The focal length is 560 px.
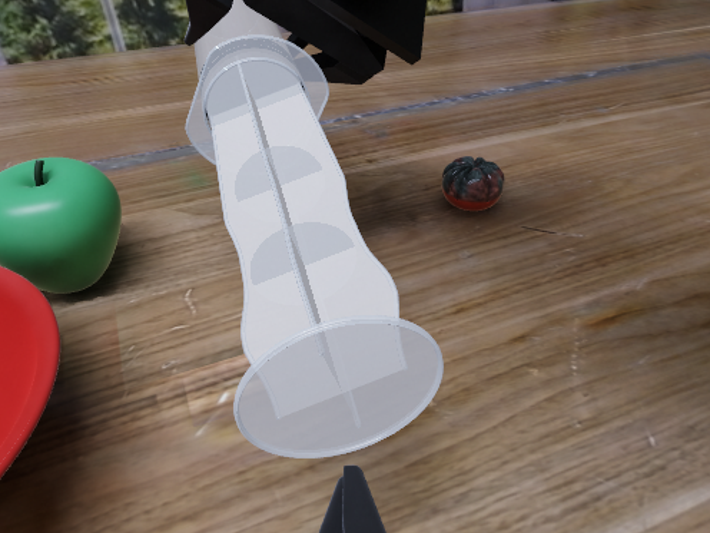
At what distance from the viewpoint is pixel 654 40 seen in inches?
25.63

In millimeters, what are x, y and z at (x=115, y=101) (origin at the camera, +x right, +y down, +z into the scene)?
(-222, -153, 507)

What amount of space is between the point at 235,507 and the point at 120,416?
2.75 inches

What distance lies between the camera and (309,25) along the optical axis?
0.234 m

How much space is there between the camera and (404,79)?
1.811ft

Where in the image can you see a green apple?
(82, 207)

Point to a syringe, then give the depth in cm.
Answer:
[341, 386], 13.0 cm

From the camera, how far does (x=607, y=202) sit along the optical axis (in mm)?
381

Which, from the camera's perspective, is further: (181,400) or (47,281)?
(47,281)

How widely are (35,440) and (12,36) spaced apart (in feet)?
1.690

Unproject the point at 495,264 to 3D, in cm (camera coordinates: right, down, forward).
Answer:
(8.3, -0.2, 32.9)

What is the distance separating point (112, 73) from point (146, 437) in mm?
449

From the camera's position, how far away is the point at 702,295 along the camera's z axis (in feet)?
1.014

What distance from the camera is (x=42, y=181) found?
27.7 cm

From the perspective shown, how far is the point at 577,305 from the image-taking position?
30.2 centimetres

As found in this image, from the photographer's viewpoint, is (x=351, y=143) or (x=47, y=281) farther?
(x=351, y=143)

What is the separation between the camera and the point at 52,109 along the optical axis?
49.2 centimetres

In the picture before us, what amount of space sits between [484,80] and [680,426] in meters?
0.397

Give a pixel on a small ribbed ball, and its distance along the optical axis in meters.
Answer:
[461,176], 0.356 meters

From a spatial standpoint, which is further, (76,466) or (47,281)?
(47,281)
